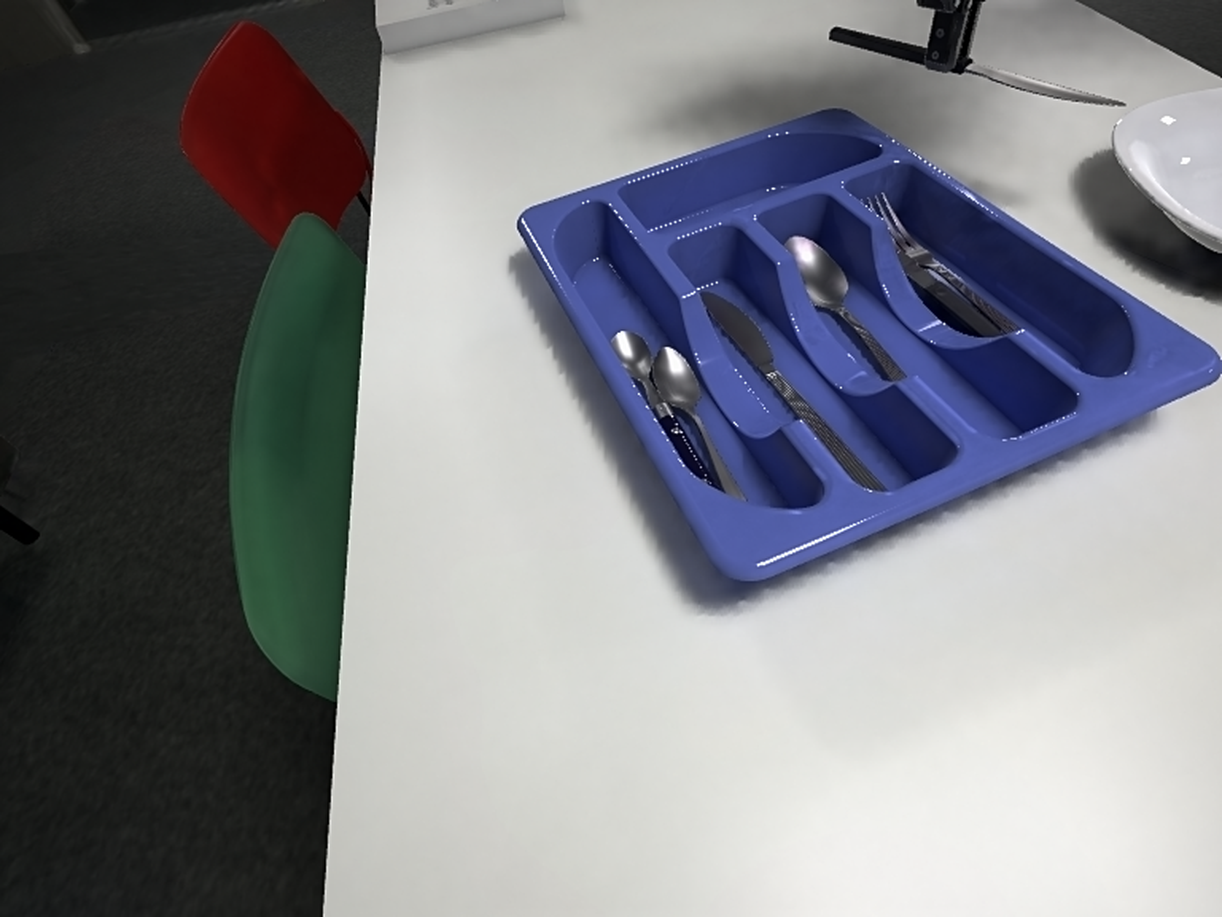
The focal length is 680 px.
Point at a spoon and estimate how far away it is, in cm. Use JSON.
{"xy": [834, 284], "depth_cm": 47.5}
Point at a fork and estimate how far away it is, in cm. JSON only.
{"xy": [972, 314], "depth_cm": 42.5}
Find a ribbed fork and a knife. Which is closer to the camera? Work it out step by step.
Ribbed fork: pixel (1004, 327), depth ≈ 42.4 cm
Knife: pixel (1003, 75), depth ≈ 46.7 cm
Compare the depths: 42.4 < 46.7
Closer to the camera: ribbed fork
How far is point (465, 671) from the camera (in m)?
0.339
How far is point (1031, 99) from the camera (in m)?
0.601
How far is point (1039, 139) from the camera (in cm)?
56.1
